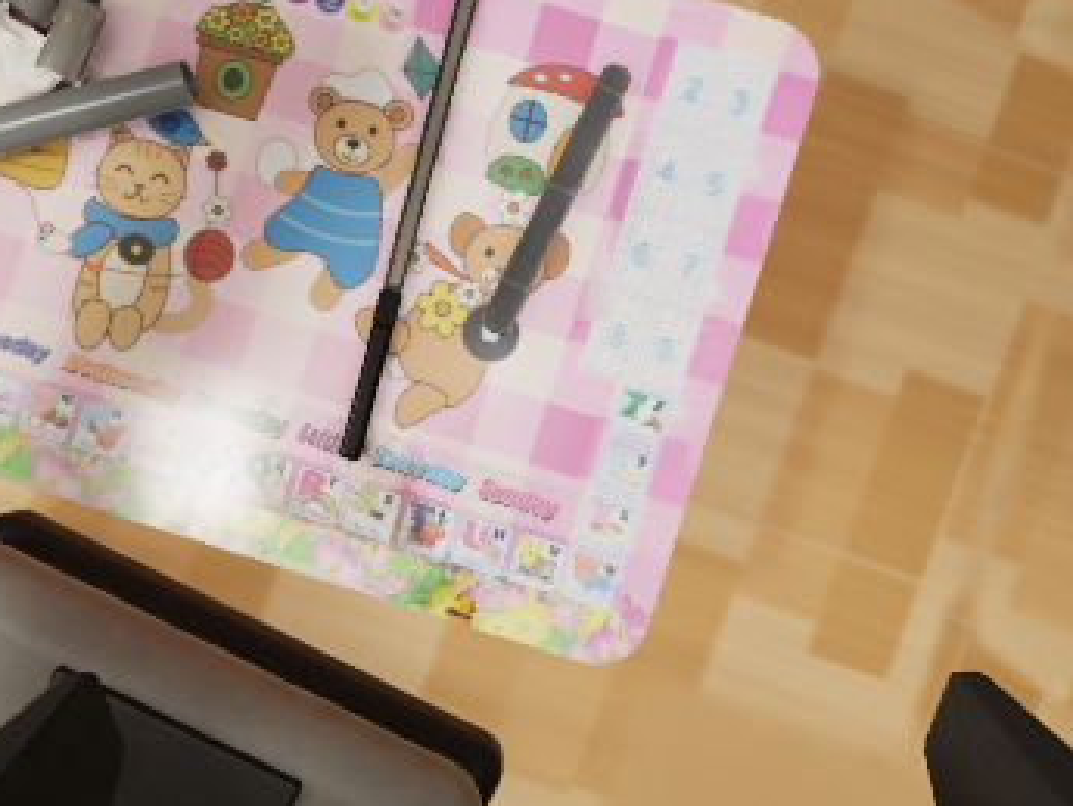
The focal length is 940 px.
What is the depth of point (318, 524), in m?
0.576
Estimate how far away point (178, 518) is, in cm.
57.6
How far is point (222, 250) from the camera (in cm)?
57.9
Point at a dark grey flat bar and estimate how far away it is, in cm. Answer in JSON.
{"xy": [502, 322], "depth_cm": 57.4}
